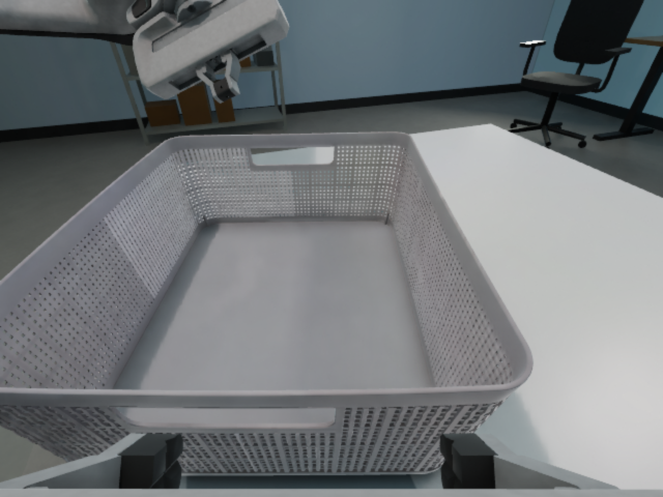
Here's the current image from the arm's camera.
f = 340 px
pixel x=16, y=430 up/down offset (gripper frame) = 2.3 centimeters down
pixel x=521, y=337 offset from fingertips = 9.9 centimeters right / 2.9 centimeters up / 5.8 centimeters forward
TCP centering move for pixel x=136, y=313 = 17.9 centimeters left / 3.3 centimeters up
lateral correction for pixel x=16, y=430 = left
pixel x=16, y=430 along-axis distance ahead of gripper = 8.4 centimeters
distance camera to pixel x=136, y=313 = 31.8 centimeters
